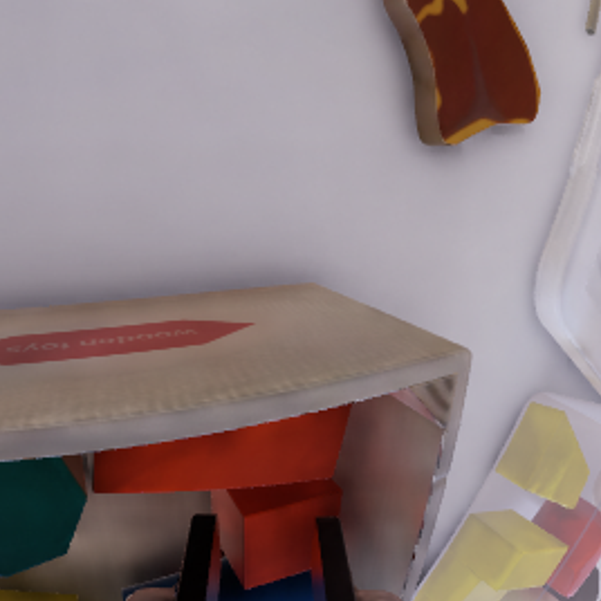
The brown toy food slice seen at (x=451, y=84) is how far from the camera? 5.3 inches.
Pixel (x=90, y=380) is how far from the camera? 2.6 inches.
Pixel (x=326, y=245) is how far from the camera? 5.5 inches.
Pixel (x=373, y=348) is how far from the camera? 3.4 inches.
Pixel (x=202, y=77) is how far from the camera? 4.3 inches.
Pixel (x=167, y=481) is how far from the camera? 3.7 inches.
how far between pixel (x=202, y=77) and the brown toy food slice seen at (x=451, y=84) 3.1 inches.
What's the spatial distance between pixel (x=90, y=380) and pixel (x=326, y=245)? 3.4 inches.
